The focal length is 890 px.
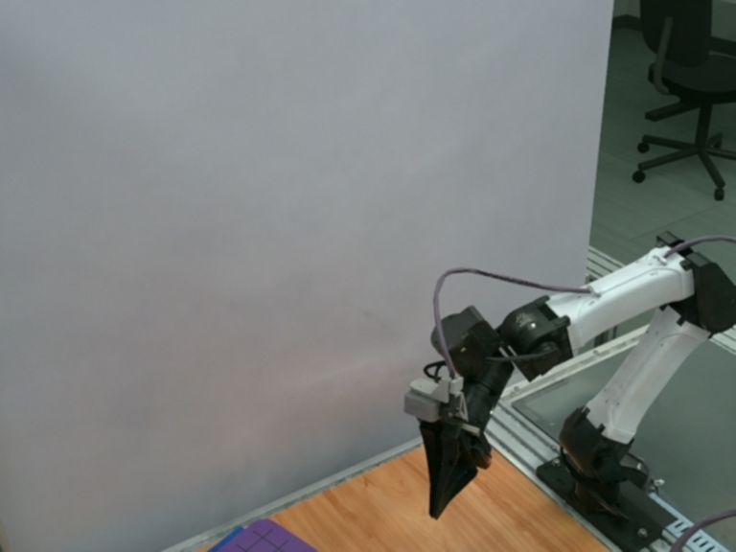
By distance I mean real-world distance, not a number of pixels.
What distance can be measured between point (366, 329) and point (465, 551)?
1.164ft

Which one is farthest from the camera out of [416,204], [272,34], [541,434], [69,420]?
[541,434]

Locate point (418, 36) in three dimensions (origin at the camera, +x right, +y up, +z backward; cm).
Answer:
(6.7, 32.0, -118.7)

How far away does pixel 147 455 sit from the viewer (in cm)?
123.6

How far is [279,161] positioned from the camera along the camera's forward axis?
3.779ft

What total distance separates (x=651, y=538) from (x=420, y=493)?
1.113 ft

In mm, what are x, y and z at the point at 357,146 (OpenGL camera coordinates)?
(-14, 177, -1209)

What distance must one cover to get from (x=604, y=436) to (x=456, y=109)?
50.2 cm

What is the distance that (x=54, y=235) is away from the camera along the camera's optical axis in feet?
3.380

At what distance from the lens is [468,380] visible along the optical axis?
3.624 feet

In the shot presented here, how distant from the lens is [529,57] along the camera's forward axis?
130.7cm

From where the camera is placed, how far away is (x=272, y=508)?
139.1cm

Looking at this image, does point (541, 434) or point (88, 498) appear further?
point (541, 434)

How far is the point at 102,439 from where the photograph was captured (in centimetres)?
118.5

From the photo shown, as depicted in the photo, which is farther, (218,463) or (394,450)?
(394,450)

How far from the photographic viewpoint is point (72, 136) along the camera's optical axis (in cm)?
99.4

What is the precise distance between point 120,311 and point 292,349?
0.910 feet

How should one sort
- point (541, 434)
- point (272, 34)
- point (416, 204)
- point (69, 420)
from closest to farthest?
1. point (272, 34)
2. point (69, 420)
3. point (416, 204)
4. point (541, 434)

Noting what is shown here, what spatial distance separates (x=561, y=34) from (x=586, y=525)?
0.723 meters

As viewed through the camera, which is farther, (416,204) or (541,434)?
(541,434)

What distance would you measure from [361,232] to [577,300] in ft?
1.082

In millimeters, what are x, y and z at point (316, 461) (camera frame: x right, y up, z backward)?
(-82, -298, -1424)

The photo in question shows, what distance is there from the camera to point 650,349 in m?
1.194
